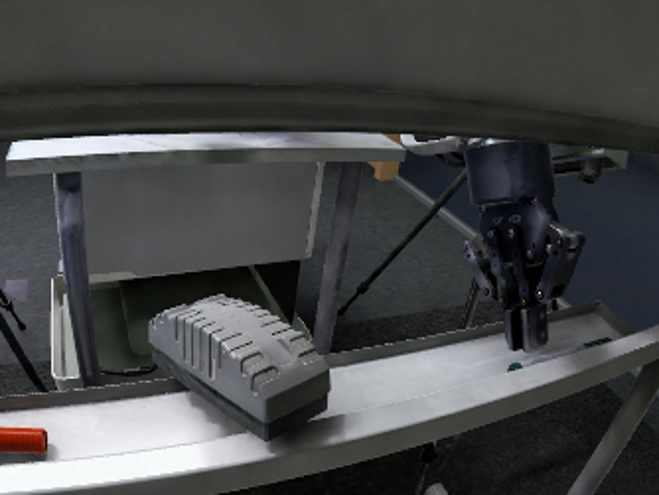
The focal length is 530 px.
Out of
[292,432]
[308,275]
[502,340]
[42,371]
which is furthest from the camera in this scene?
[308,275]

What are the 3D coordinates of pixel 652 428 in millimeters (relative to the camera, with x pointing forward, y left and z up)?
(1295, -950, -529)

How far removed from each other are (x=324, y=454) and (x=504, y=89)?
0.783 ft

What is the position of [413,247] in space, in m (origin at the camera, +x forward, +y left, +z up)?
(2.167, -0.346, 0.000)

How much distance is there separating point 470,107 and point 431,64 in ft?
0.103

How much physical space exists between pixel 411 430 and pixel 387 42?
0.797ft

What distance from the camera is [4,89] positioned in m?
0.173

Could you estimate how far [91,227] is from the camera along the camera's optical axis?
0.832m

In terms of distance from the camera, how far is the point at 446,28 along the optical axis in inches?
9.20

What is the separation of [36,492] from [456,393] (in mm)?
285

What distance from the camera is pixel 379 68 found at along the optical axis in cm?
23.2

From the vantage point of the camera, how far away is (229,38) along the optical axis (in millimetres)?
200

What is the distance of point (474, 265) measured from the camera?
0.464 m

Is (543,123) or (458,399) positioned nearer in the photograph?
(543,123)

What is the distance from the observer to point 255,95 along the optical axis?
0.691 ft

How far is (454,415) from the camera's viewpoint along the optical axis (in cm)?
34.8

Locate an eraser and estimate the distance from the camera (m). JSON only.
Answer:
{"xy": [221, 355], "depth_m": 0.314}

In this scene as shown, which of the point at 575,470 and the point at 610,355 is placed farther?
the point at 575,470
